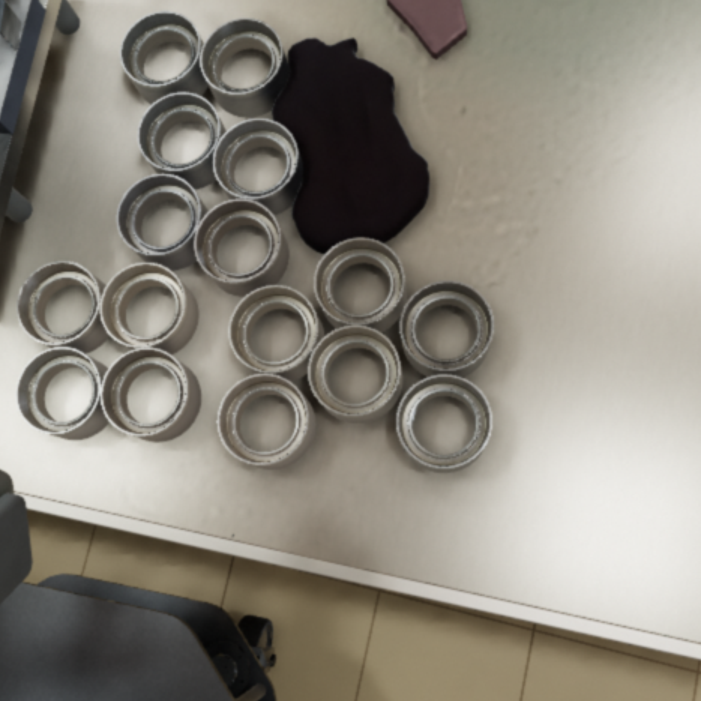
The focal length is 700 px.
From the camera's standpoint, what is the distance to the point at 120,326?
1.873 ft

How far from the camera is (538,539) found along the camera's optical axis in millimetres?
505

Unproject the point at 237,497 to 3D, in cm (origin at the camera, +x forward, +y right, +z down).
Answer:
(54.3, -8.9, 11.8)

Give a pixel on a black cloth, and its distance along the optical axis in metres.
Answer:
(364,182), 0.584 metres

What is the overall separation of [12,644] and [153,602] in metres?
0.22

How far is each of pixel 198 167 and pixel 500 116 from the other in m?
0.25

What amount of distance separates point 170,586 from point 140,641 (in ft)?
1.41

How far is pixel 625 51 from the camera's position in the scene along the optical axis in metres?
0.61

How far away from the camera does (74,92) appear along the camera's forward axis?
0.67 metres

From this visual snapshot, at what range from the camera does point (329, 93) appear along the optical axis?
2.013 feet

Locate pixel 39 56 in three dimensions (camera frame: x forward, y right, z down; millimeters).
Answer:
(584, -241, -225)

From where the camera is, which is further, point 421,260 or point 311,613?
point 311,613

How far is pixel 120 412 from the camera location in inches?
21.67

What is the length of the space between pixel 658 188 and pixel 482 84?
0.17 metres

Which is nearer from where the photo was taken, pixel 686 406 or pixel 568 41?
pixel 686 406

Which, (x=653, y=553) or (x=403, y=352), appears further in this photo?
(x=403, y=352)

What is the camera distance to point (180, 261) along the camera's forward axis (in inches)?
23.35

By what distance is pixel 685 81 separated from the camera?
0.59m
